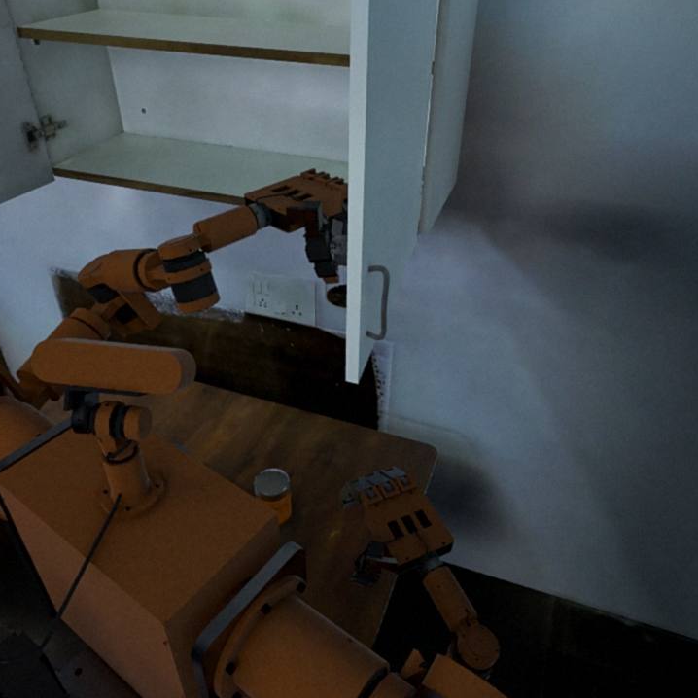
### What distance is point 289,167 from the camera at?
Looks like 142.4 centimetres.

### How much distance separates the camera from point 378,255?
It's roughly 83.8 centimetres from the lens.

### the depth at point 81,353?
I'd say 59.7 centimetres.

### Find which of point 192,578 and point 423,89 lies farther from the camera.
I'd go with point 423,89.

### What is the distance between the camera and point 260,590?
Looks like 61.4 centimetres.

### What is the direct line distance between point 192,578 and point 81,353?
Close to 24.8 centimetres.

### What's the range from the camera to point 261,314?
I'd estimate 183.1 centimetres.

